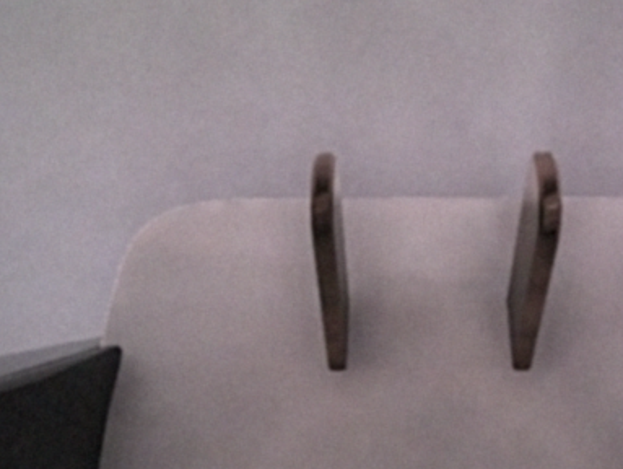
**what depth is the spot at pixel 88,282 at**
approx. 14.2 centimetres

**What's the distance from my viewpoint to the spot at pixel 425,246?**
approx. 7.0 centimetres

**Which has the larger distance to the camera, the spot at pixel 436,41 or the spot at pixel 277,334?**
the spot at pixel 436,41

**How far away from the viewer does the spot at pixel 389,422 sit?**
approx. 6.0 centimetres

